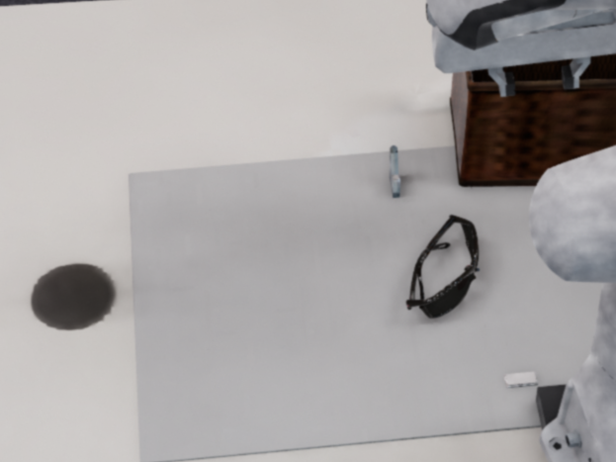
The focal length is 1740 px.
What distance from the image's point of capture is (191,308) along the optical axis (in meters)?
1.811

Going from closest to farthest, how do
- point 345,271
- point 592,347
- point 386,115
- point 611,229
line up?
point 611,229 < point 592,347 < point 345,271 < point 386,115

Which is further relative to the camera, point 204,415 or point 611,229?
point 204,415

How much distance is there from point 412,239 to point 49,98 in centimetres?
47.0

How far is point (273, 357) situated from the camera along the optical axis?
5.797 feet

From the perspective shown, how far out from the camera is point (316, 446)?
1.696 m

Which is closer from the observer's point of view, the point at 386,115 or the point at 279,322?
the point at 279,322

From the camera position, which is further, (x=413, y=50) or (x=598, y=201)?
(x=413, y=50)

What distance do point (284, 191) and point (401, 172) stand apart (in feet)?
0.436

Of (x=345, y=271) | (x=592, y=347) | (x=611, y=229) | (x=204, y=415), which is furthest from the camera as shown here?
(x=345, y=271)

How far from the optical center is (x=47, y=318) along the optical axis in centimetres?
181.1

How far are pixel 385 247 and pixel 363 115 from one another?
0.203 meters

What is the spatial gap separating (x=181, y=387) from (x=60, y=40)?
1.774 feet

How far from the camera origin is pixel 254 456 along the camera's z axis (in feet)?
5.558

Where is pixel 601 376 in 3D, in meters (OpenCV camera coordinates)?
(0.265, 0.131, 1.563)

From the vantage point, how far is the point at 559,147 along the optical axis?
186.8 centimetres

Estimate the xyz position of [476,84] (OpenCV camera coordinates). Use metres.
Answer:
(0.174, -0.152, 1.801)

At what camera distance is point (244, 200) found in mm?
1907

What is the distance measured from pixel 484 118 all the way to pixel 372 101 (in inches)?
8.15

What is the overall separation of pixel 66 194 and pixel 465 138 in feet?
1.454

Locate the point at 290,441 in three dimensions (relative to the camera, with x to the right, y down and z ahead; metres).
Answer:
(-0.017, 0.206, 1.700)

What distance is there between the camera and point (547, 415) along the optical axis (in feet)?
5.529

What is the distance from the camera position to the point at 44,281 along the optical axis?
1.843 metres
